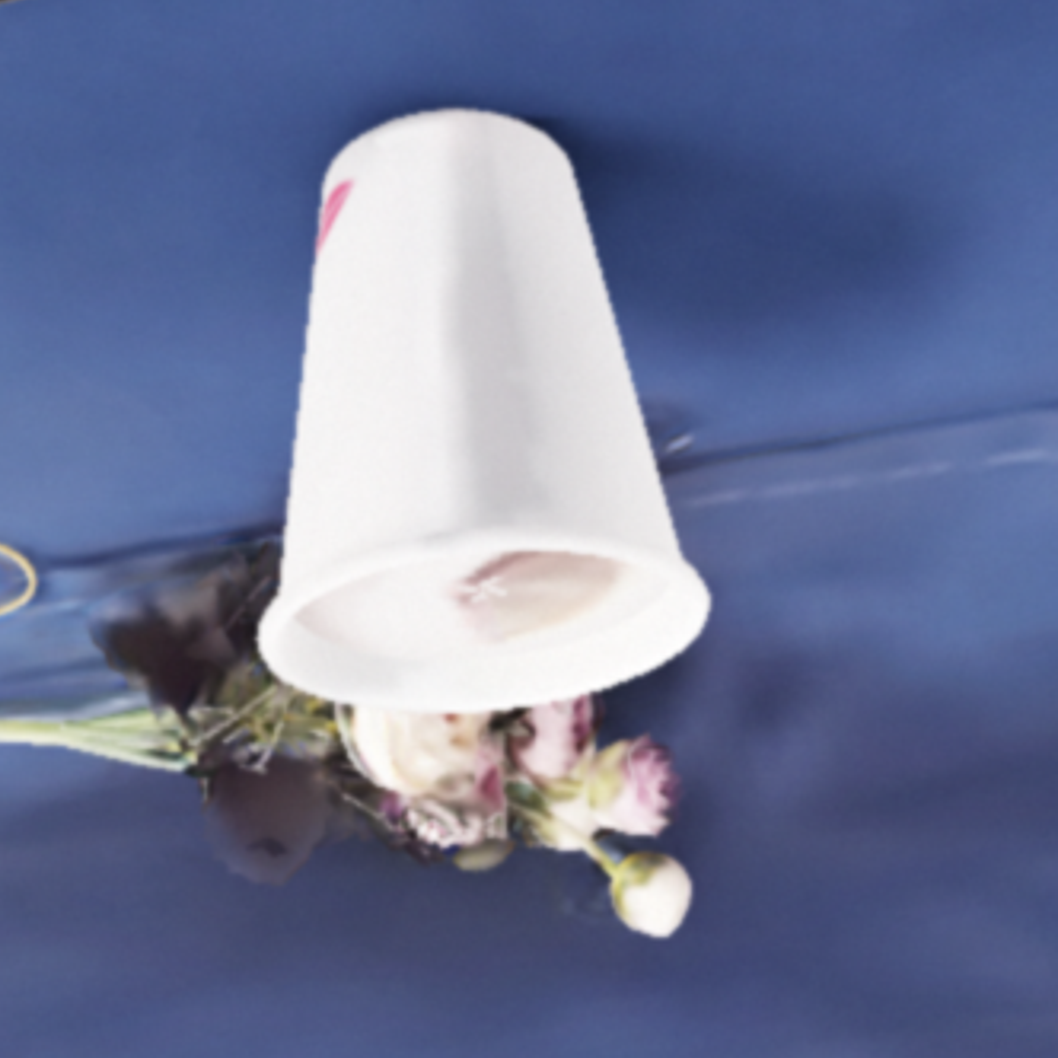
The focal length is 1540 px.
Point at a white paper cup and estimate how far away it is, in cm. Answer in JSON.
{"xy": [470, 355], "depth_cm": 23.9}
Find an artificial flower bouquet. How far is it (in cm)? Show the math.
Pixel: (269, 728)
Edges: (202, 837), (277, 557)
Size in the image = sqrt((277 - 202)^2 + (837 - 557)^2) = 290 px
True size: about 7.7 cm
Depth = focal length * true size / size in the image = 1540 * 7.7 / 290 = 40.9 cm
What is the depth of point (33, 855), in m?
0.526
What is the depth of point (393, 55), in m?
0.259
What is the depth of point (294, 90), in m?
0.264
